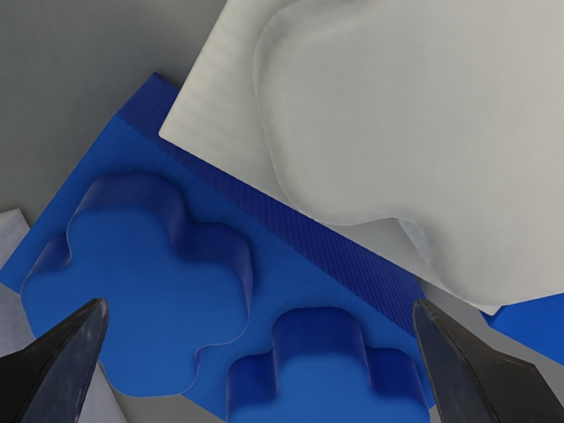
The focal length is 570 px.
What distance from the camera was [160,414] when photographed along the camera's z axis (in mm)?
631

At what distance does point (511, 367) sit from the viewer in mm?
101

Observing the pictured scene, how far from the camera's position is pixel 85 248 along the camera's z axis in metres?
0.32

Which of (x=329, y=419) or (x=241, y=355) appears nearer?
(x=329, y=419)

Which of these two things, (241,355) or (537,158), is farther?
(241,355)

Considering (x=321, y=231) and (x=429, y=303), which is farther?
(x=321, y=231)

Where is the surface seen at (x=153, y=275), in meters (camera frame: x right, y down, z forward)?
(-0.074, 0.037, 0.327)

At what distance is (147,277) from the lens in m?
0.33

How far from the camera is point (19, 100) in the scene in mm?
489

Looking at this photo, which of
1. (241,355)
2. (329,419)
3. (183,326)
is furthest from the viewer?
(241,355)

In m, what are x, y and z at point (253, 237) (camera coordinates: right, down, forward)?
(-0.019, 0.017, 0.377)

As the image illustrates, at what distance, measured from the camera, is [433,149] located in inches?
5.85

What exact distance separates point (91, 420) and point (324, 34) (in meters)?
0.53

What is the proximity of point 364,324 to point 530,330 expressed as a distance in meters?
0.18

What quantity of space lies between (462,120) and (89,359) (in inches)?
4.13

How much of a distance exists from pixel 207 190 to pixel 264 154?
0.17 metres

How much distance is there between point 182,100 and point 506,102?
104 mm

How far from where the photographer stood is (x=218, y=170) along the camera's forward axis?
39.7cm

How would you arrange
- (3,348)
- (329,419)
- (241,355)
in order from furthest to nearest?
1. (3,348)
2. (241,355)
3. (329,419)

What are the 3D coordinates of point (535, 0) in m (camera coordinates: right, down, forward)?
(0.059, -0.049, 0.135)

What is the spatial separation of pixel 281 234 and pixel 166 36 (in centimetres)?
20.6

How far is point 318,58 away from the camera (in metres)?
0.14

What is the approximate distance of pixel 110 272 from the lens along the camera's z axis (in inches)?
12.84
